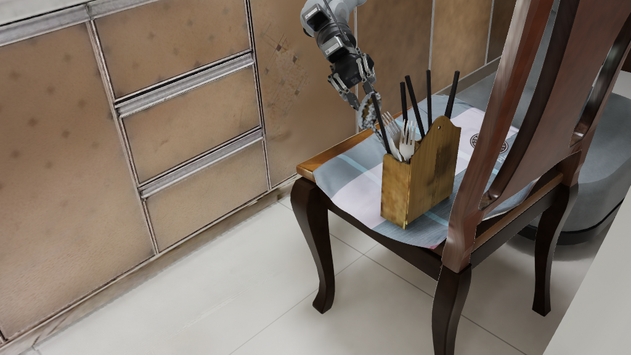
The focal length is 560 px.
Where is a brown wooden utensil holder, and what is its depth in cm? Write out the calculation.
Pixel: (437, 152)
Edges: (380, 201), (459, 146)
Size in the image = √((459 - 380)² + (201 - 146)²) = 96 px
Physical size ≈ 17.7 cm
Distance = focal length × physical size / size in the image = 560 × 17.7 / 96 = 103.2 cm
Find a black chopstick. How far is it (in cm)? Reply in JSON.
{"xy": [420, 123], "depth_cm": 104.4}
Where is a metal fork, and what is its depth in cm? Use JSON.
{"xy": [408, 151], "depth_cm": 93.9}
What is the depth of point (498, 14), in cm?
236.3
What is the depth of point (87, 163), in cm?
130.2
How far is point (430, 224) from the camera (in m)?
1.049
